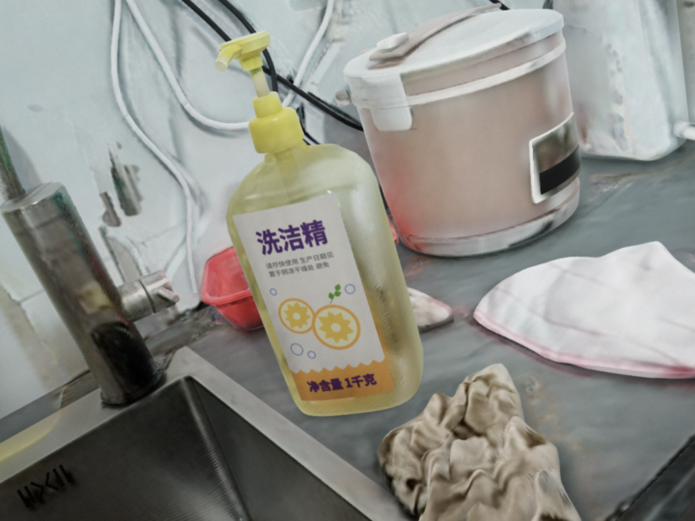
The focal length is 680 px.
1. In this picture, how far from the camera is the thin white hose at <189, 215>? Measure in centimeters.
76.5 centimeters
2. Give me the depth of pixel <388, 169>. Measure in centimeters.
72.6 centimeters
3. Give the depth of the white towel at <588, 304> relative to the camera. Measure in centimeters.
54.9 centimeters
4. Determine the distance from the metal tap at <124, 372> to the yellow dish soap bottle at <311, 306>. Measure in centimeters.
24.7 centimeters
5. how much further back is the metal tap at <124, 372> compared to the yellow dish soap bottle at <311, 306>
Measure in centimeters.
15.0 centimeters
